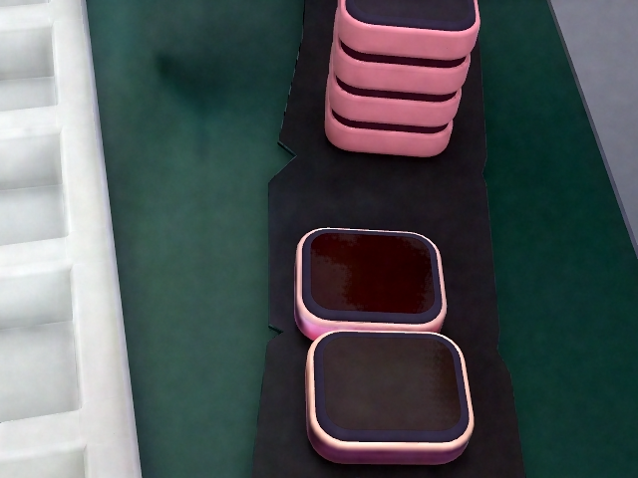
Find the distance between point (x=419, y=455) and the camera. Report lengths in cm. It's 27.6 centimeters away.
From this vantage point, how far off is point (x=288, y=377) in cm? Its depth is about 30.0 centimeters.
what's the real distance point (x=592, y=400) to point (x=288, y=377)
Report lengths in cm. 10.1 centimeters or so.
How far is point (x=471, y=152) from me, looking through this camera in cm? It's 37.6 centimeters away.
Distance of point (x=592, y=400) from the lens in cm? The depth is 30.8 centimeters.
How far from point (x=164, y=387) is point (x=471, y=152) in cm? Just about 15.9 centimeters.
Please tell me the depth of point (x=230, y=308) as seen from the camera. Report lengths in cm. Somewhere near 32.0 centimeters.
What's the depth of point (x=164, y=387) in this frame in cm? About 29.7 centimeters from the camera.
